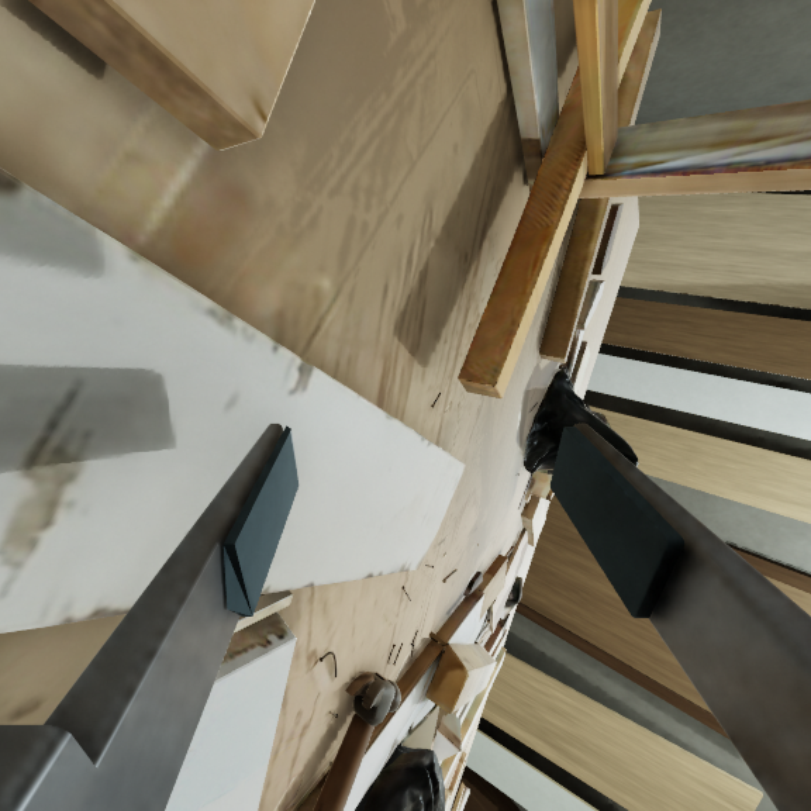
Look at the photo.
What horizontal-and-vertical displacement aligns the gripper with the hammer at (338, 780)? Report lengths in meters.
0.050 to the left / 0.320 down

how do i move the hand so it points straight at the wooden batten at (570, 285), left/right and up/down
Report lengths in meters.
0.217 to the right / 0.001 up

Measure the sideways offset of the surface at (523, 166) from the jaws. Report lengths in meters.
0.094 to the right

How do I reposition the tool tip sideways and up or down so it's aimed at the surface at (490, 64)? Report lengths in meters.
0.048 to the right / 0.149 up

whats the distance to the surface at (451, 531) from the gripper fingers
Report lengths in meters. Just the number.
0.327

How far to go forward till I'm level with the wooden batten at (570, 285)? Report lengths in meters. Just the number.
0.384

With 0.4m more along my pointing direction, would I still be short of the surface at (523, 166)? (yes/no)
no

